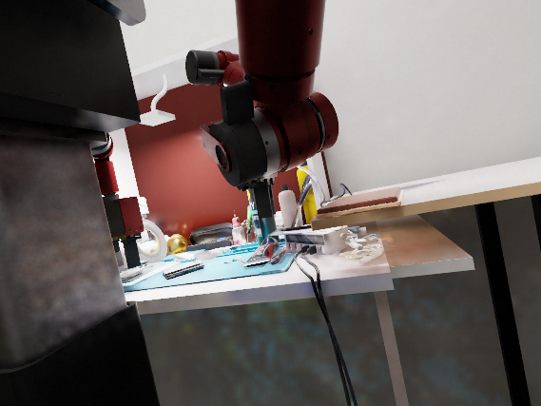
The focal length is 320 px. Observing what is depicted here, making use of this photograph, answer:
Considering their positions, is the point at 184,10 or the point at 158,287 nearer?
the point at 158,287

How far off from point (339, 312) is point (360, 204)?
2.136ft

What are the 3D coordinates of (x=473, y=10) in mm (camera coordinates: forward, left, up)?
(839, -527, 500)

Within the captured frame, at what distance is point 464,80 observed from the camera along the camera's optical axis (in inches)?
33.86

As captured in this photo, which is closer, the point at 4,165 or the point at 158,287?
the point at 4,165

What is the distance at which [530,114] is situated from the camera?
830 millimetres

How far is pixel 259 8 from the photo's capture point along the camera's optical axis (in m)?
0.27

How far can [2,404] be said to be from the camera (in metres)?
0.29

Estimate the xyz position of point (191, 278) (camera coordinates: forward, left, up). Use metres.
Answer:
(0.657, 0.164, -0.155)

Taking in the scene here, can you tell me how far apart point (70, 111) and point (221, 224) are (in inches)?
26.47

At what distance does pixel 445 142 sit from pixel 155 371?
1287 mm

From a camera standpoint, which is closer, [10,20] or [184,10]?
[10,20]

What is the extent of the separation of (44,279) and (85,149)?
0.17 meters

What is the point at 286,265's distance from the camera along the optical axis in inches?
22.89

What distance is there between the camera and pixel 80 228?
37.4 cm

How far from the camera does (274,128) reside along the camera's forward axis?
0.36 meters

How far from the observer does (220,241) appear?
924 millimetres

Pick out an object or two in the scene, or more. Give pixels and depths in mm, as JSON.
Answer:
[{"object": "shiny gold sphere", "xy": [181, 242], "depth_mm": 973}, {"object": "blue repair mat", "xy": [155, 281], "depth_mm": 692}, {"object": "brown flat case", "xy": [381, 202], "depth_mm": 456}, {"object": "large scissors", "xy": [303, 194], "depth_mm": 818}]
